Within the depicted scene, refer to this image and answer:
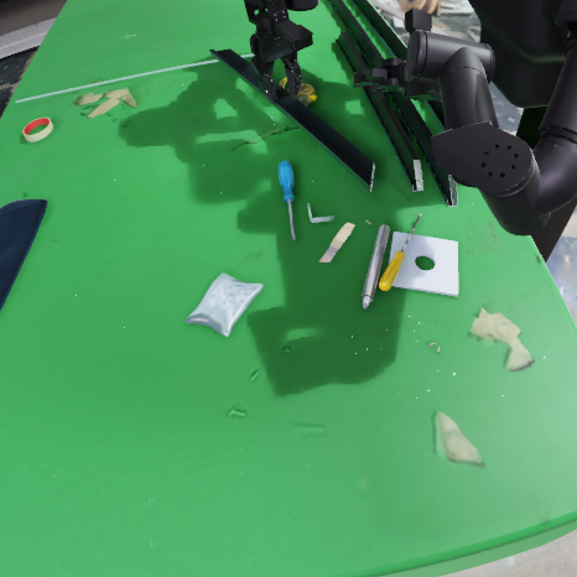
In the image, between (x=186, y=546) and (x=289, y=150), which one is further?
(x=289, y=150)

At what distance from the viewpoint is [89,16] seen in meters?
1.587

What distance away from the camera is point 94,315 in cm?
76.8

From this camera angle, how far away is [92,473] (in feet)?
2.002

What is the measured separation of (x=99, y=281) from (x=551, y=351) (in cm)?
77.0

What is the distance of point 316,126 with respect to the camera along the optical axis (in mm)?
939

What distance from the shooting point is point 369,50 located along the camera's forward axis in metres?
1.212

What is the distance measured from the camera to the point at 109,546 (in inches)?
21.66

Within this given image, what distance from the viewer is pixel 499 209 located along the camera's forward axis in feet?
1.715

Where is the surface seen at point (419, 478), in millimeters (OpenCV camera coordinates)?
(178, 251, 602)

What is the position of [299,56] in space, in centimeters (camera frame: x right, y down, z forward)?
(4.0, -64.5, 125.3)

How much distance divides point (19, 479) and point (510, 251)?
2.934 feet

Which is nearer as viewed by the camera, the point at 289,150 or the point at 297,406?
the point at 297,406

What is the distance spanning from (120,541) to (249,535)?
171 mm

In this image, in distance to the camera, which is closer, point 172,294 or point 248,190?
point 172,294

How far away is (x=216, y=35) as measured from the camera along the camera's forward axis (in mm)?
1367

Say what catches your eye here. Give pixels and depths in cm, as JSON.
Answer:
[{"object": "navy cloth", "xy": [4, 235], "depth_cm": 86.8}, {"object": "black metal frame bar", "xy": [329, 135], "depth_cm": 91.7}, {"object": "white plate", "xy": [440, 284], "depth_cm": 77.7}]

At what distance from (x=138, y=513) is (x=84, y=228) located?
21.97 inches
